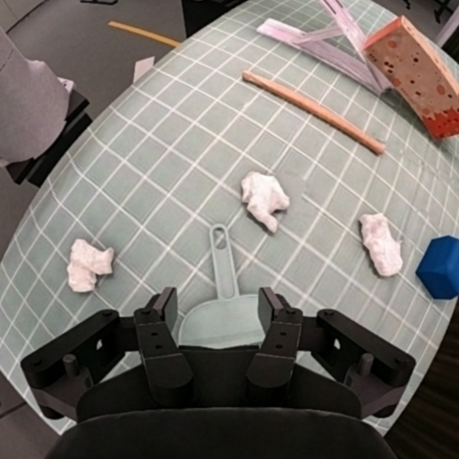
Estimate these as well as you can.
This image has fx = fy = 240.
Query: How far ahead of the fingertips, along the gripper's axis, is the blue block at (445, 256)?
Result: About 5.6cm.
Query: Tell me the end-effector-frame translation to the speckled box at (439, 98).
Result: It's 34.1cm to the right, 22.8cm up and 9.1cm forward.
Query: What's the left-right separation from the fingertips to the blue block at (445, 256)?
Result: 28.6cm to the right, more or less.
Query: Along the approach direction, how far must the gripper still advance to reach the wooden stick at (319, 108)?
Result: Close to 14.8cm.
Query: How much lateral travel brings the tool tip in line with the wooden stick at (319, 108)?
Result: Something like 13.8cm to the right.
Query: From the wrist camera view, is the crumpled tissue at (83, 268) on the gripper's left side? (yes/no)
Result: yes
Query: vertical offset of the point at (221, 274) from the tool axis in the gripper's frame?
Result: The up/down move of the end effector in its own frame that lines it up with the point at (221, 274) is 1.1cm down.
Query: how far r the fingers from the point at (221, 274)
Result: The point at (221, 274) is 10.0cm away.
